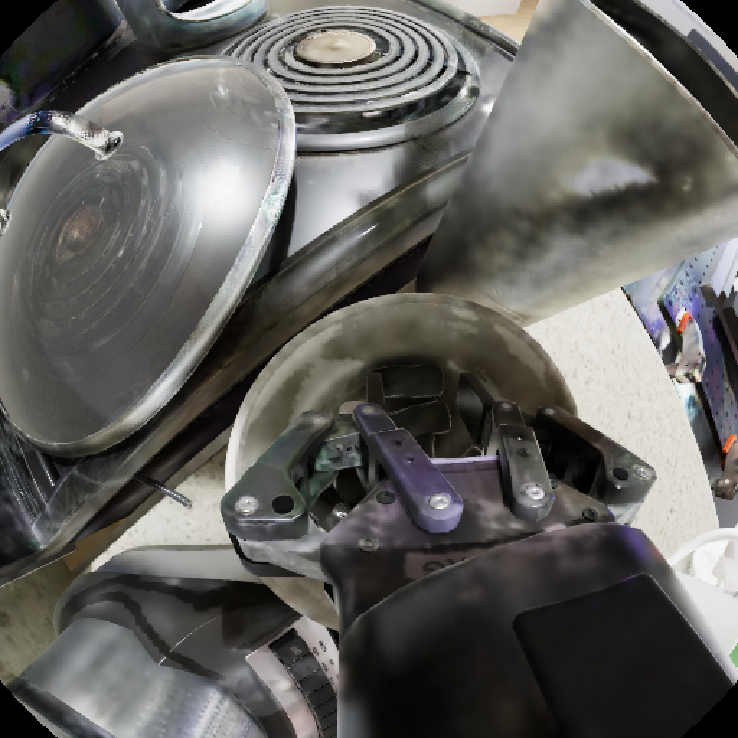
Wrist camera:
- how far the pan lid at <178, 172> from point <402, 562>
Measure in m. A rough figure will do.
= 0.18
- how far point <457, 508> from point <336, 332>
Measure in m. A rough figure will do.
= 0.09
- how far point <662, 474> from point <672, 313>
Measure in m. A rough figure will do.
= 0.20
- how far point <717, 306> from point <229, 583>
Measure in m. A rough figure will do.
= 0.62
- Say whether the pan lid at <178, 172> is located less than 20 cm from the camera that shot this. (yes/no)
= Yes.
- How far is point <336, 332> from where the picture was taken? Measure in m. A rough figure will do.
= 0.14
